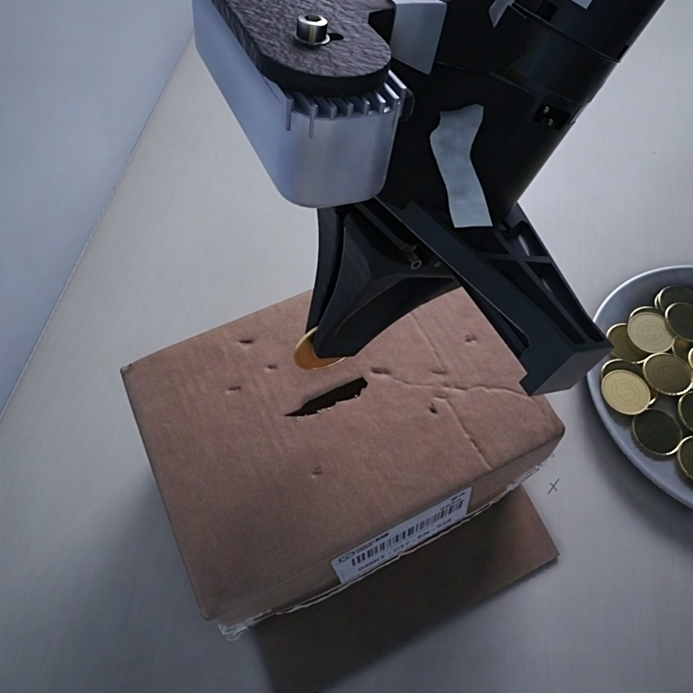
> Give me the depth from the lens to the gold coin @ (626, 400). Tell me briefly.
The camera is 38.5 centimetres from the gold coin @ (626, 400).
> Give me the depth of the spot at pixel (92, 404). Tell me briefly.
The camera is 38.8 centimetres from the spot at pixel (92, 404).
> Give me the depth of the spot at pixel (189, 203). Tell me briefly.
The camera is 47.5 centimetres from the spot at pixel (189, 203).
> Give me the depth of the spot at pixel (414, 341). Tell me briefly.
The camera is 29.5 centimetres from the spot at pixel (414, 341).
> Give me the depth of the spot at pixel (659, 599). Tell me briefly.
The camera is 33.4 centimetres from the spot at pixel (659, 599).
